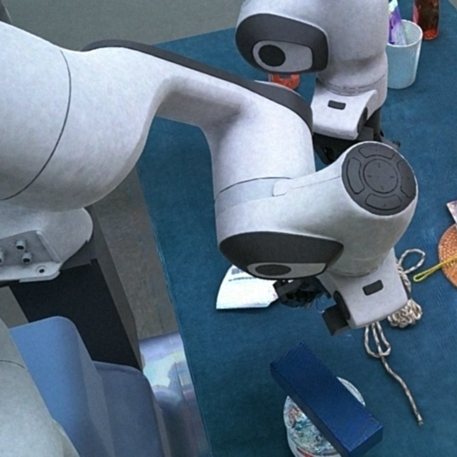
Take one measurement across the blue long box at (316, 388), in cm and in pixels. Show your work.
True size ≈ 15.9 cm
Edges: (284, 352), (369, 449)
Apparent size = √((369 − 284)² + (449 − 352)²) = 129 px
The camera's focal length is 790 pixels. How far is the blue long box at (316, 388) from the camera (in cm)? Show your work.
Distance = focal length × true size / apparent size = 790 × 15.9 / 129 = 97.4 cm
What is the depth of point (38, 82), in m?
0.48
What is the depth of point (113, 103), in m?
0.53
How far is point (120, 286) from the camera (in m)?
1.48
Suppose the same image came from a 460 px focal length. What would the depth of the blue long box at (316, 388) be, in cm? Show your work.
Distance = focal length × true size / apparent size = 460 × 15.9 / 129 = 56.7 cm
